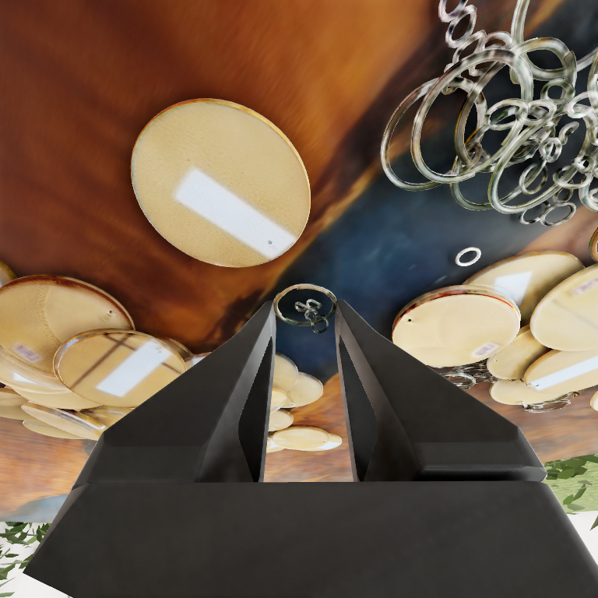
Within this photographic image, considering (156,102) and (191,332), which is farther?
(191,332)

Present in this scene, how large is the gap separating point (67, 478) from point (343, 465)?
364mm

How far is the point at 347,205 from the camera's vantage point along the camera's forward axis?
0.288 feet

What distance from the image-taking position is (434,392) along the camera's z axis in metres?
0.055

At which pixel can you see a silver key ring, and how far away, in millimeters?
[311, 321], 119 millimeters

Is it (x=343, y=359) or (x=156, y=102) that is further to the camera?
(x=343, y=359)

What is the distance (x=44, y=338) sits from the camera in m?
0.114

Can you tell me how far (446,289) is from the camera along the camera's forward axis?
112 millimetres

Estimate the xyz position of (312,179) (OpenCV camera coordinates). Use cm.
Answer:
(0.4, -3.5, 8.1)

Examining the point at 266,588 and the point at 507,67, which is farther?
the point at 507,67

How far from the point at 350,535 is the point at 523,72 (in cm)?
8.9

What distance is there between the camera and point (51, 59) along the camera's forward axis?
0.199ft

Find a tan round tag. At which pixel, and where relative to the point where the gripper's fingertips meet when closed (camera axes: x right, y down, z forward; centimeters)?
(438, 320), offset (5.7, 0.4, 0.1)

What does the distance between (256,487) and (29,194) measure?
0.339 ft

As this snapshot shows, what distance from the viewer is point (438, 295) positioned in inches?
4.40

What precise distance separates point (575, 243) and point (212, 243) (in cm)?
12.8

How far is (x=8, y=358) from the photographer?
0.119 metres

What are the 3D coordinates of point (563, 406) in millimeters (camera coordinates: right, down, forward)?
(197, 80, 208)

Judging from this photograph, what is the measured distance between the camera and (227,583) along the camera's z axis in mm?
34
